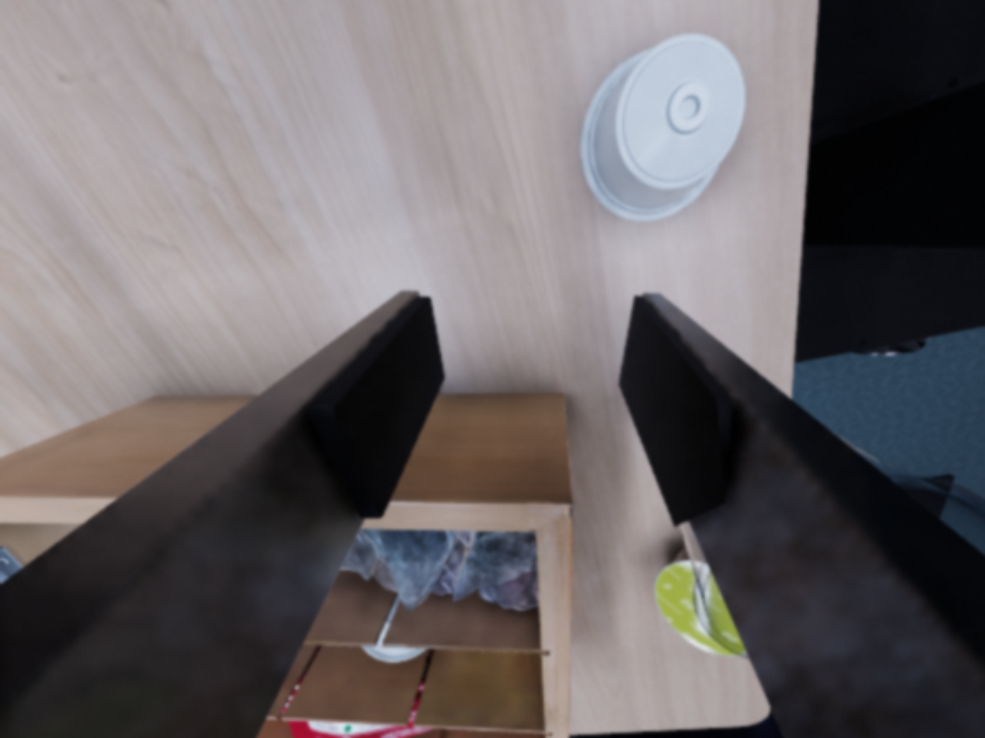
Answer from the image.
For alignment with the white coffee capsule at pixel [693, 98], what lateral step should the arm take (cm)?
Right by 4.5 cm.
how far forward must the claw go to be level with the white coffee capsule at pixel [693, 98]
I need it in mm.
44 mm.
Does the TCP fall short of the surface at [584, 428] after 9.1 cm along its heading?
Nope.
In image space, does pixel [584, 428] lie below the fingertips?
Yep.
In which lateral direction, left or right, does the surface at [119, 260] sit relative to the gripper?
Left.
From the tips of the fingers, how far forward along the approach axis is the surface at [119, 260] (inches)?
3.2 in.
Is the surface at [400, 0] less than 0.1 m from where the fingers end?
Nope.
